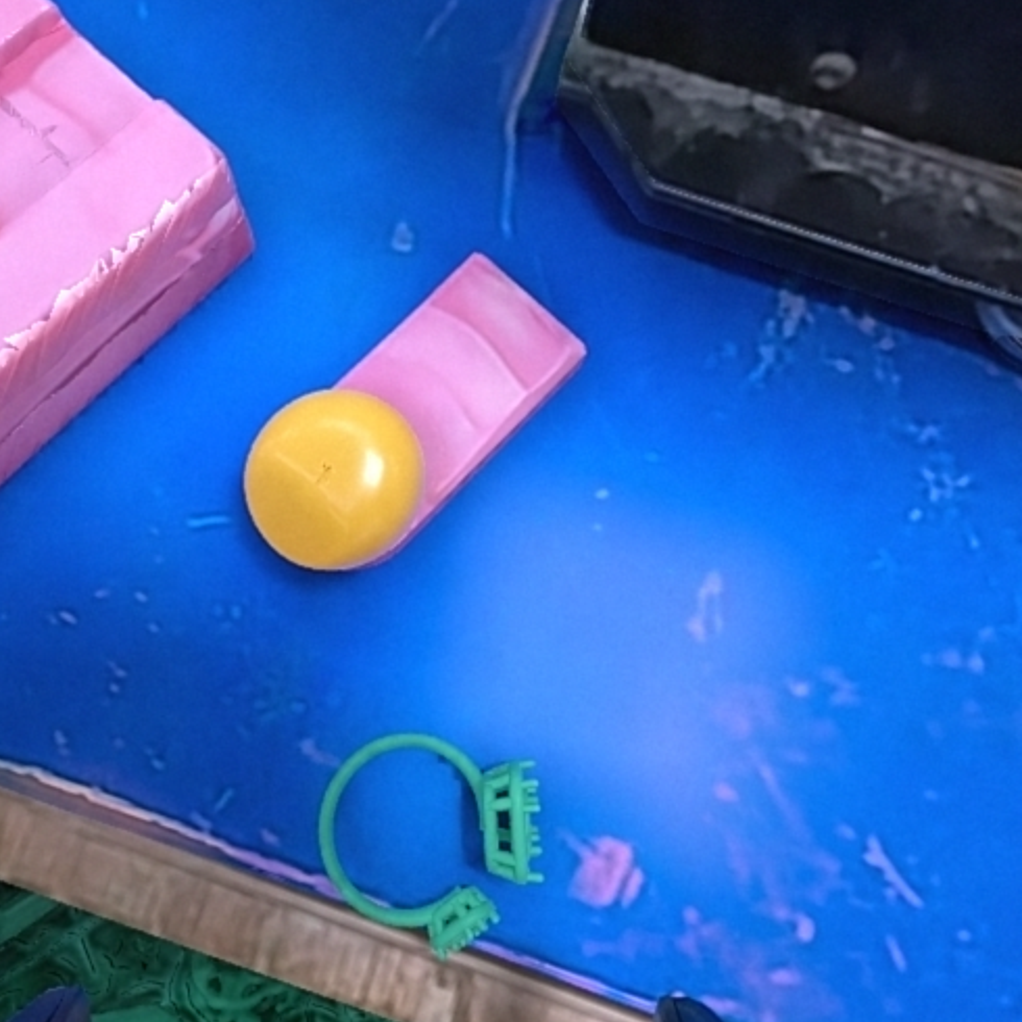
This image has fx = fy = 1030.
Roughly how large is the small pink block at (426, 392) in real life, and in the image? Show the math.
True size ≈ 4.7 cm
Edge pixels: (273, 546), (525, 294)
Apparent size = √((525 - 273)² + (546 - 294)²) = 356 px
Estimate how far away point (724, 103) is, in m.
0.138
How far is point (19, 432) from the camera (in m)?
0.128
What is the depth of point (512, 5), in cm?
16.0
